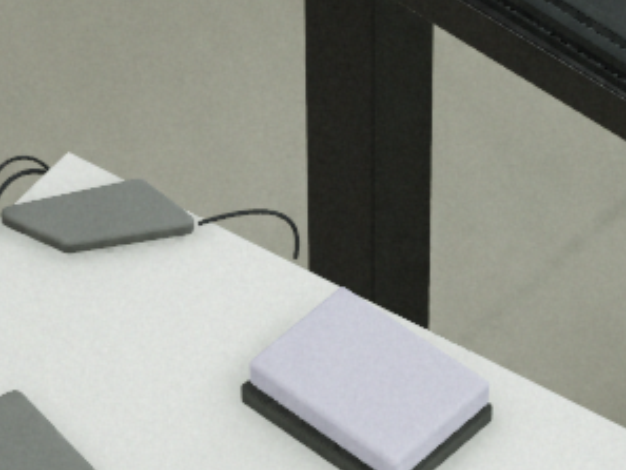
Range to the power adapter at (89, 213) (meters)? No need to be exact.
2.1 meters
which one closer to camera, pixel (199, 5) or the pale lavender block at (395, 428)?
the pale lavender block at (395, 428)
Determine whether pixel (154, 235) is positioned at a distance of less than 5 meters from the camera. True or false?
true
